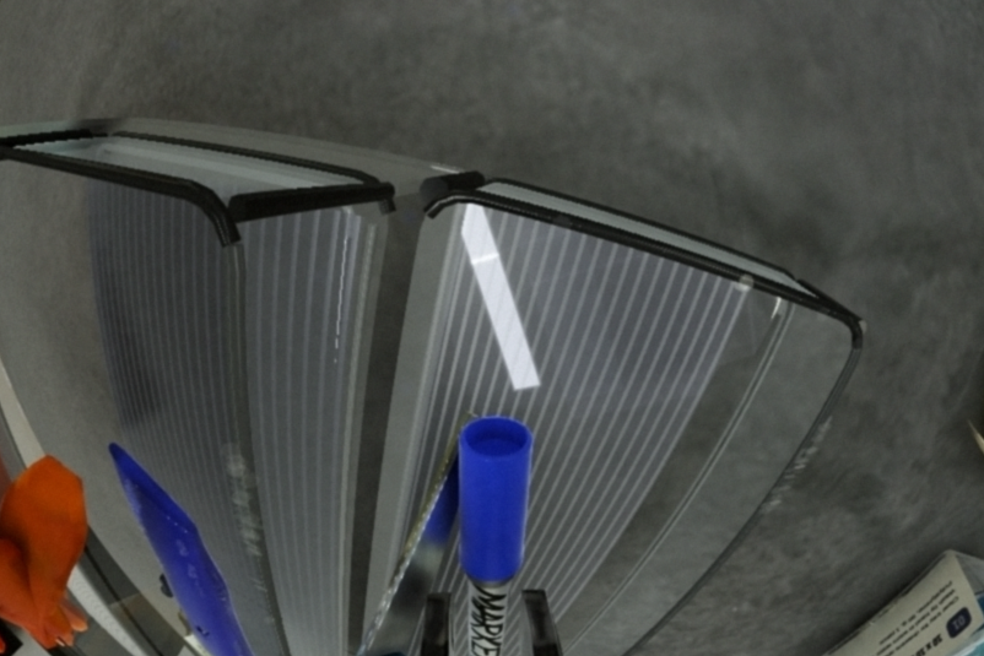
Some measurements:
Q: What's the distance from the claw tips to the spot at pixel (285, 49)? In mm, please.
A: 163
Q: How far left or right of the fingertips is the spot at pixel (369, 434)? In mm, please. Count right as positive.
A: -35
Q: How far must you still advance to be level with the spot at pixel (369, 434)? In mm, please.
A: 25
